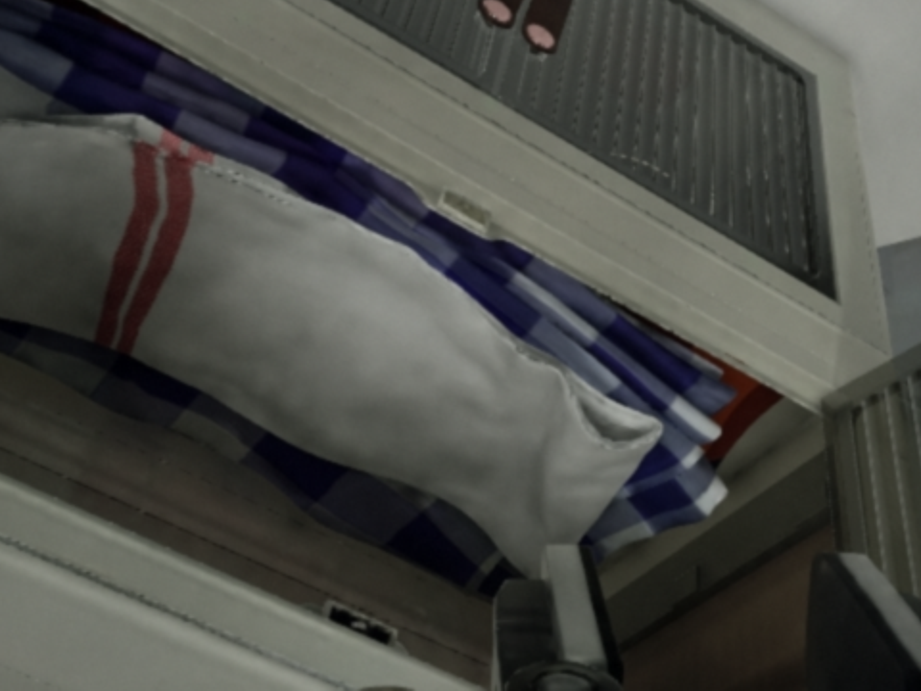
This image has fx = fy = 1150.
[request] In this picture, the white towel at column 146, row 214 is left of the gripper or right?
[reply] left
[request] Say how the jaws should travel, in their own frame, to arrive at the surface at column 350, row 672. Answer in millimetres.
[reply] left by 61 / down by 78 / forward by 132
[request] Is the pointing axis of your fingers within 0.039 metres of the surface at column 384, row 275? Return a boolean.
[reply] False
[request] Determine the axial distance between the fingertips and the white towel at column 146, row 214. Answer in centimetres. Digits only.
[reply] 35.6
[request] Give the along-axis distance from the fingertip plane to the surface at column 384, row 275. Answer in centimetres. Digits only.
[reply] 34.2
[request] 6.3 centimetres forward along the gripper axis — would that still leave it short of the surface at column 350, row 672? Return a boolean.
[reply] True
